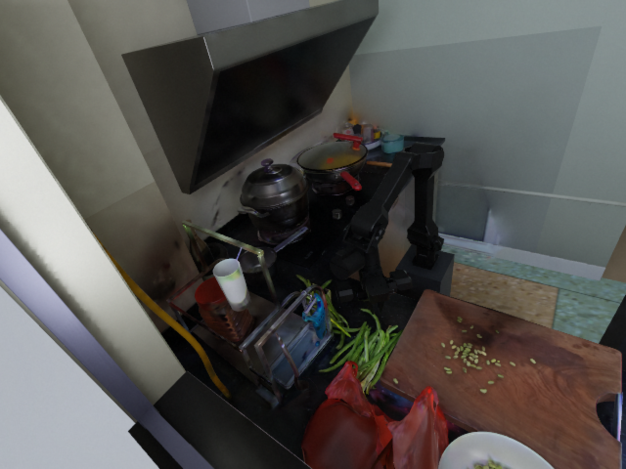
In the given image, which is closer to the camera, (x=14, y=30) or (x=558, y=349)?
(x=14, y=30)

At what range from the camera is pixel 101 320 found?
457 mm

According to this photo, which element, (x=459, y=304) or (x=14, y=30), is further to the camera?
(x=459, y=304)

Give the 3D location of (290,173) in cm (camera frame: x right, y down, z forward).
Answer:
(-8.7, -22.3, 117.5)

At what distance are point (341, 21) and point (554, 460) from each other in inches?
50.23

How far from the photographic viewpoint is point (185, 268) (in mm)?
952

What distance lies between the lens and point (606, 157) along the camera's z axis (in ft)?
4.980

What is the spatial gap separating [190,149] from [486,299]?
169.4 cm

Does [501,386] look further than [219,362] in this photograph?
No

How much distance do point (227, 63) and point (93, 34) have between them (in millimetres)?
418

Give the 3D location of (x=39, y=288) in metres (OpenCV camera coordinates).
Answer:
(-0.322, 0.064, 0.360)

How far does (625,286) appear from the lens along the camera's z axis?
1.772 meters

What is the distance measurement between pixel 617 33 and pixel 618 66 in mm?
121

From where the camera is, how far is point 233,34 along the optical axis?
767mm

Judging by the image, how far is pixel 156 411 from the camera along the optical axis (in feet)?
1.710

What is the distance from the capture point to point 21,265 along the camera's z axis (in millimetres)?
340

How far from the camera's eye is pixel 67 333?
395 millimetres
